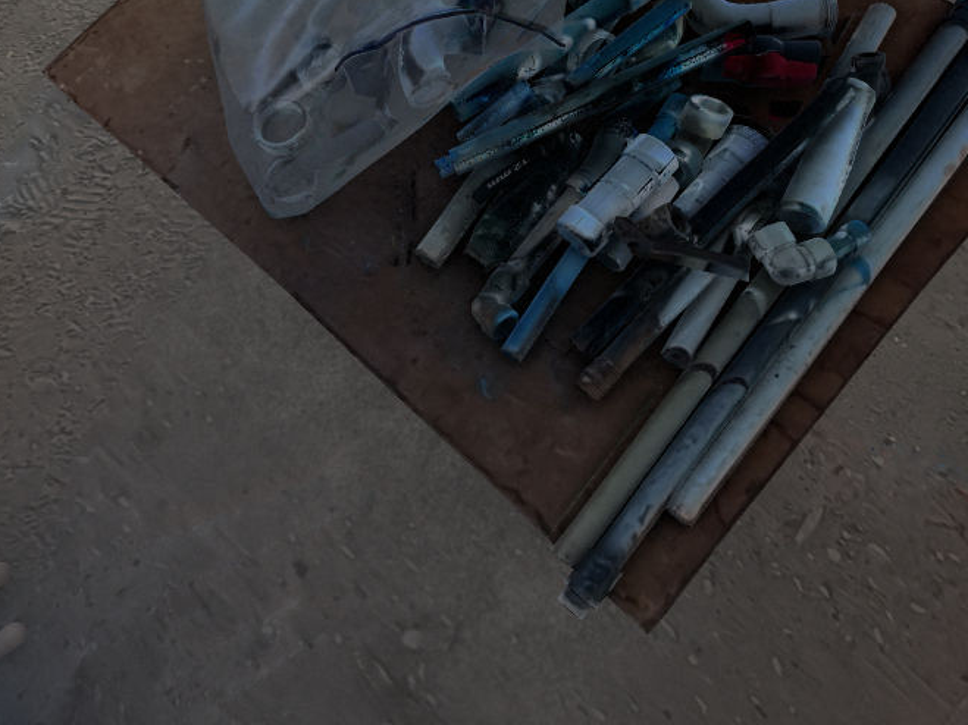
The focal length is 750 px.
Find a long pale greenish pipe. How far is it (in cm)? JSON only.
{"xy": [748, 303], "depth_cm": 58.4}
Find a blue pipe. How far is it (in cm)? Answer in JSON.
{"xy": [605, 93], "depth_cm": 61.9}
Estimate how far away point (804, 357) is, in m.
0.569
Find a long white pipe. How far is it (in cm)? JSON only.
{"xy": [792, 370], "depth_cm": 56.7}
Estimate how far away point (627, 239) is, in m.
0.569
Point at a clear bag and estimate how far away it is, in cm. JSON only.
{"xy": [342, 19], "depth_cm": 55.4}
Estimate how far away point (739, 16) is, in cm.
64.3
